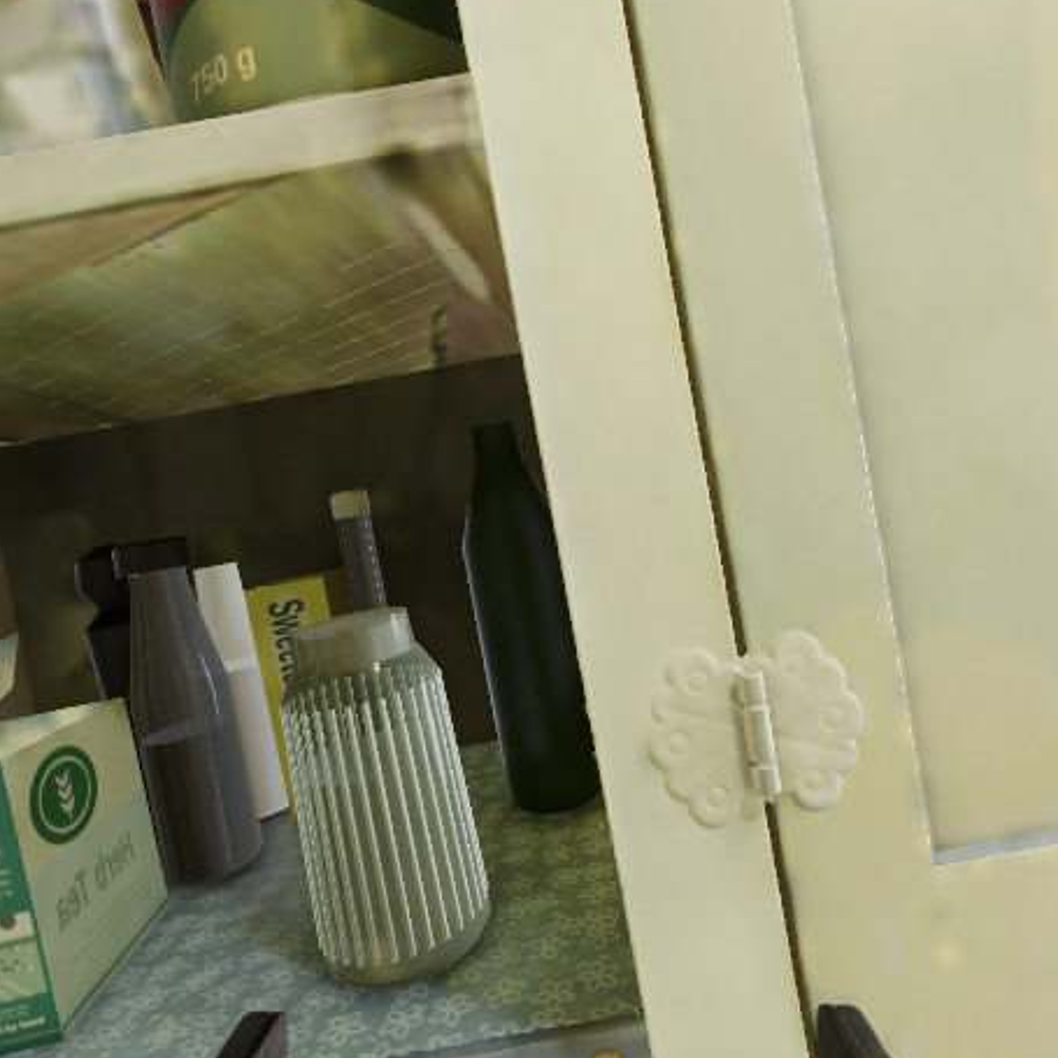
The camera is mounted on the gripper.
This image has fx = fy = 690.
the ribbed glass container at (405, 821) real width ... 6.4 cm
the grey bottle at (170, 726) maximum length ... 18.4 cm
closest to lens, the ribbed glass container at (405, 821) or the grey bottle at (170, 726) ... the ribbed glass container
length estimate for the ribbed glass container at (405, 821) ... 11.6 cm
